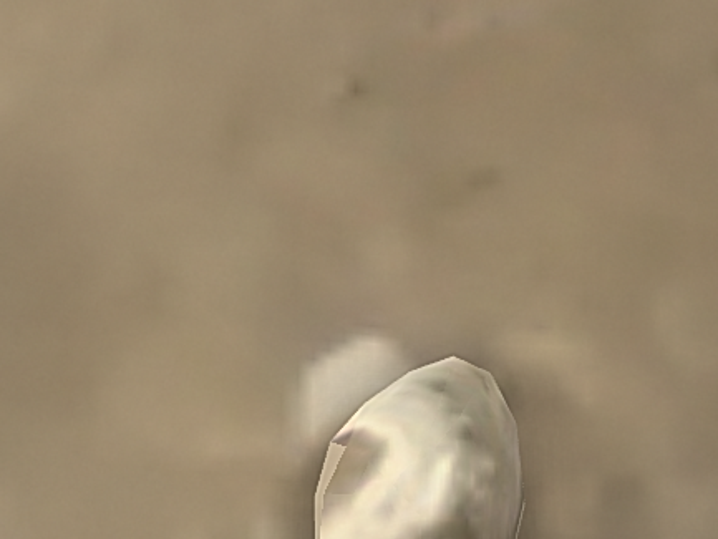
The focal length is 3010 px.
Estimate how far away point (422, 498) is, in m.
0.621
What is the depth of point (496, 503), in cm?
63.2
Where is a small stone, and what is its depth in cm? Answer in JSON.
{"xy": [425, 529], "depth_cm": 62.1}
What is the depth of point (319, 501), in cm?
63.6
